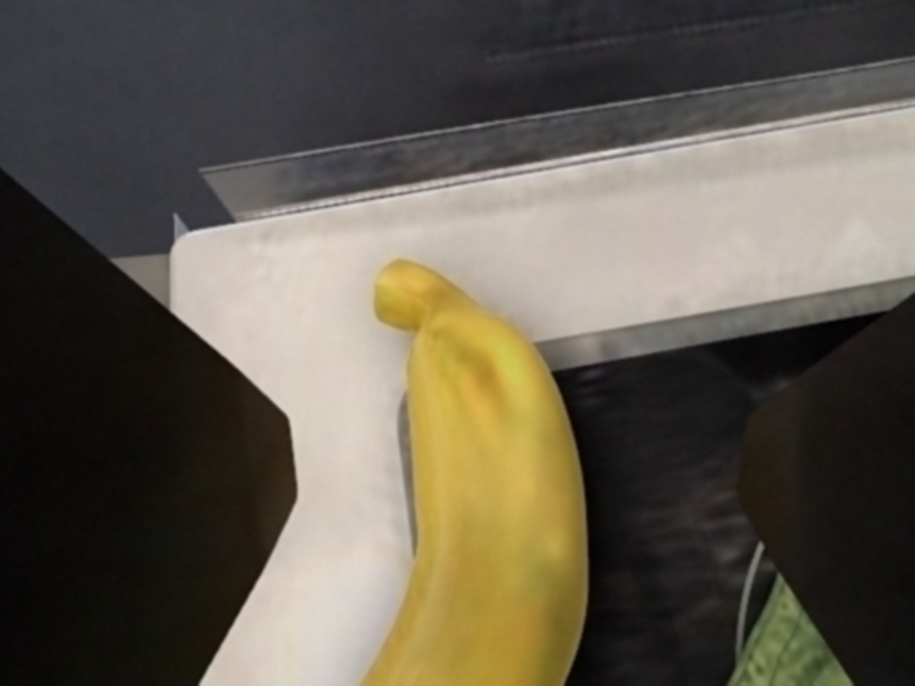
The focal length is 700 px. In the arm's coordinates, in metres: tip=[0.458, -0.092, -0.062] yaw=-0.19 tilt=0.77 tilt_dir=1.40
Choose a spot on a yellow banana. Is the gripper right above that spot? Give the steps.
Yellow banana: at (505, 443)
Spot straight below the gripper: (515, 487)
Offset right in the picture ≈ -0.001 m
Offset up in the picture ≈ 0.007 m
Picture right, in the arm's axes = (cos(yaw), sin(yaw)) = (cos(-0.19), sin(-0.19)) = (0.982, -0.189)
Picture up, in the arm's axes = (-sin(yaw), cos(yaw)) = (0.189, 0.982)
Move = offset right × picture right + offset up × picture up = -0.001 × (0.982, -0.189) + 0.007 × (0.189, 0.982) = (0.000, 0.007) m
New position = tip + move = (0.458, -0.092) + (0.000, 0.007) = (0.458, -0.085) m
Length of the move = √(0.000² + 0.007²) = 0.007 m
Lined up (within 0.02 m)? 0.007 < 0.02, so yes
